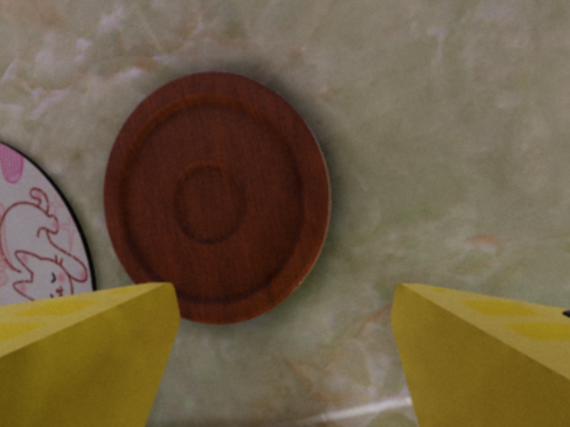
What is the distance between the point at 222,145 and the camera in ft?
0.426

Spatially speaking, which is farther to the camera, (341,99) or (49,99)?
(49,99)

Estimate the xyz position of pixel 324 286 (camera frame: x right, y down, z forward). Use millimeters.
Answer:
(18, 33, 126)

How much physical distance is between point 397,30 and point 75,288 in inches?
7.92

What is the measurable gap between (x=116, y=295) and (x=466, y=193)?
0.119 m

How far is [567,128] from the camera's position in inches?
3.96

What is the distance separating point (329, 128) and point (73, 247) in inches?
5.92

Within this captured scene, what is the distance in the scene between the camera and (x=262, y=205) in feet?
0.408

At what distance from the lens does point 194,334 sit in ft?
0.479

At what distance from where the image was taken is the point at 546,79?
10.3cm

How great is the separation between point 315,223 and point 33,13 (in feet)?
0.637

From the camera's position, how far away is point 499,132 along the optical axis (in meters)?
0.107

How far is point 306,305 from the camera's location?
0.422ft

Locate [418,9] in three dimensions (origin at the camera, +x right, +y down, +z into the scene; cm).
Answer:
(5.2, -7.7, 11.6)

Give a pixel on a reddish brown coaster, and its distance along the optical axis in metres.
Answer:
(252,172), 0.126 metres

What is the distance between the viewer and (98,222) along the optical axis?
16.3cm

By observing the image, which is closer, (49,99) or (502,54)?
(502,54)

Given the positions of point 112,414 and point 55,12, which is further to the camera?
point 55,12
